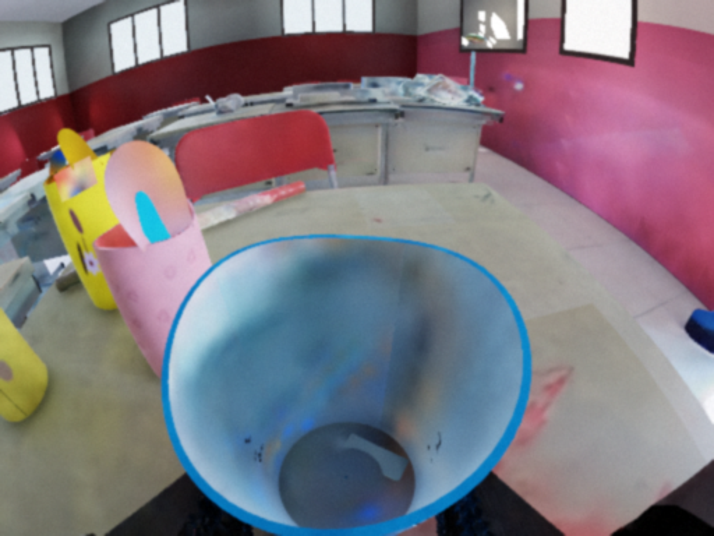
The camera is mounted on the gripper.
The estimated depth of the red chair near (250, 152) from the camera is 82.1 cm.
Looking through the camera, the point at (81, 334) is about 19.2 cm away.
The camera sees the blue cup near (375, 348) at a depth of 10.5 cm.
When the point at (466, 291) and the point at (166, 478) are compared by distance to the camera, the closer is the point at (466, 291).
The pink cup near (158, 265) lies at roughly 12.8 cm from the camera.
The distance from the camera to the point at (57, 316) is 20.7 cm.
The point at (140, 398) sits 15.4 cm from the camera.
